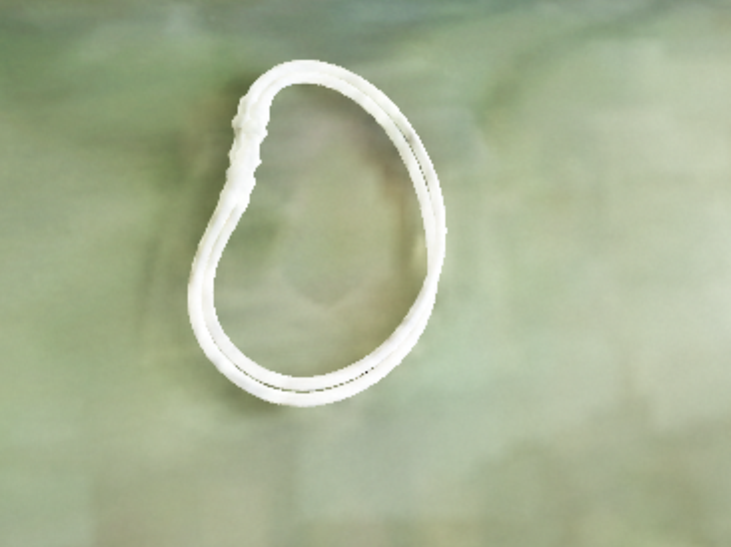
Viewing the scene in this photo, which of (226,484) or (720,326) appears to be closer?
(226,484)

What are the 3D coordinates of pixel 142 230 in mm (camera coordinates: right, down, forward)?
(-34, -7, 135)

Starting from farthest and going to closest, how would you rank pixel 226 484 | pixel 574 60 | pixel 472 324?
1. pixel 574 60
2. pixel 472 324
3. pixel 226 484

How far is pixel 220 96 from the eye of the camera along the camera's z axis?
0.146m

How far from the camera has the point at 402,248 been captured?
14.8 centimetres

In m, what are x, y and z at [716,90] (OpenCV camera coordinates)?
(0.074, -0.039, 0.185)

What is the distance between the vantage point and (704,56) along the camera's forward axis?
0.187m

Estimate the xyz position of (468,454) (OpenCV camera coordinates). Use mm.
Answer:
(16, 28, 140)

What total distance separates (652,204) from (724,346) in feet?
0.097

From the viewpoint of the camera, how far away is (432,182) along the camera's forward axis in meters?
0.150

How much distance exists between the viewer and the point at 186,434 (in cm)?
12.7

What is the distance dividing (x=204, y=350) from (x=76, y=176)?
0.033 metres

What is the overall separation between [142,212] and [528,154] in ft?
0.233

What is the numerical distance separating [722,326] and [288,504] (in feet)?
0.291

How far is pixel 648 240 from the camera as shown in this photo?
0.166 meters

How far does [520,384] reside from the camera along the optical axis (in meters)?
0.147

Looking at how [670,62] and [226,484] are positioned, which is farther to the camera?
[670,62]

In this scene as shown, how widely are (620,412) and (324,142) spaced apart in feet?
0.224

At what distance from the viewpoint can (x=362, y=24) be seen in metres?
0.161

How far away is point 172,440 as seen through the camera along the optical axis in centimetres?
12.6

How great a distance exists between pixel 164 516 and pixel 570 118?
0.338 feet

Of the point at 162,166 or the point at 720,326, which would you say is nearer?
the point at 162,166

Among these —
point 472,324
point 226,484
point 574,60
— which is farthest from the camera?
point 574,60
